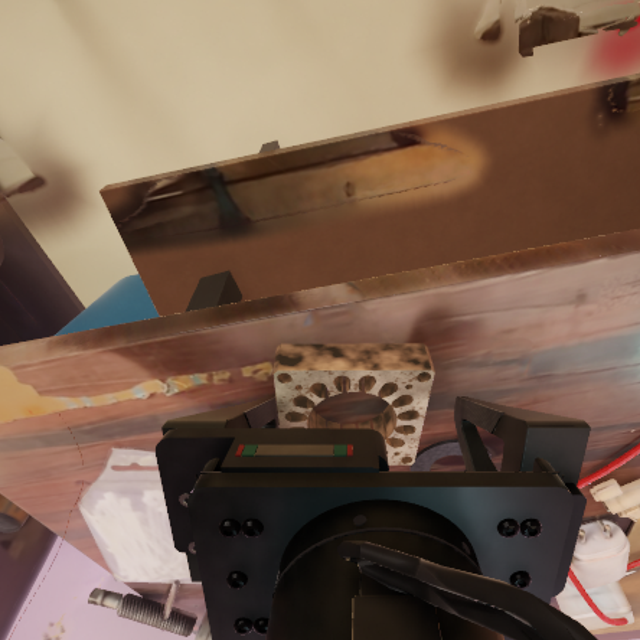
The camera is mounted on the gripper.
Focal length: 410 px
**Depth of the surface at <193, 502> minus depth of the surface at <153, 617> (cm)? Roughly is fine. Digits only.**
-24

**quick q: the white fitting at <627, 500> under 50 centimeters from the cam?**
yes

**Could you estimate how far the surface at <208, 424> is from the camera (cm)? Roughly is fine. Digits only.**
13

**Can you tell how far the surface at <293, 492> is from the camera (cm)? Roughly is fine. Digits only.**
10

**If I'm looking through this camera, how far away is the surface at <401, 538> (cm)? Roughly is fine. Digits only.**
9

